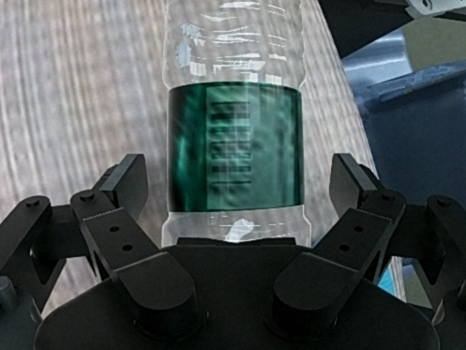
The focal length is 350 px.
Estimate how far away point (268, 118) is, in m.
0.128
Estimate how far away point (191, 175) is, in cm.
12.7
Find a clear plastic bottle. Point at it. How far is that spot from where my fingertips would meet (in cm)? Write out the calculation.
Where the fingertips would meet: pixel (238, 170), depth ~ 15.4 cm
Clear plastic bottle: pixel (237, 171), depth ~ 12.3 cm
Forward = object depth - fingertip depth = 12.3 - 15.4 = -3.1 cm
Right of the fingertips ~ 0.0 cm
Down from the fingertips ~ -0.3 cm
Straight-line distance = sqrt(forward**2 + right**2 + down**2) = sqrt((-3.1)**2 + 0.0**2 + (-0.3)**2) = 3.1 cm
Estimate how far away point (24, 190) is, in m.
0.146
